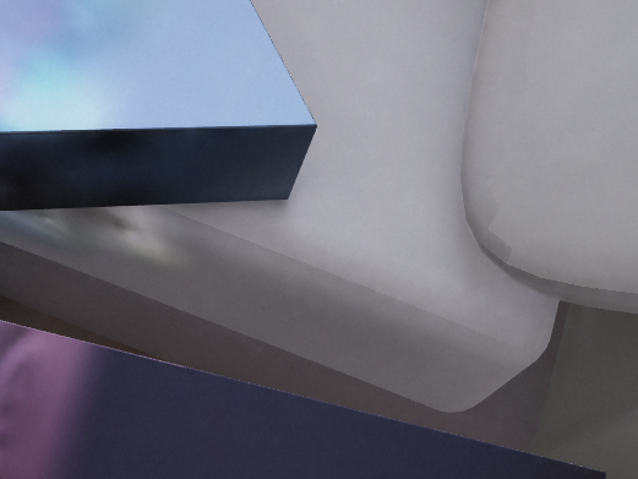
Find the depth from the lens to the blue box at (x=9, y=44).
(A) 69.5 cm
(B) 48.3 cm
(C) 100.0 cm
A
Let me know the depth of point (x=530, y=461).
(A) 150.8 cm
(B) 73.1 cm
B
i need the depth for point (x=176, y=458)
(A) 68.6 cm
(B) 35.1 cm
A
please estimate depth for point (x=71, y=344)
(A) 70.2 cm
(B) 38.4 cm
A
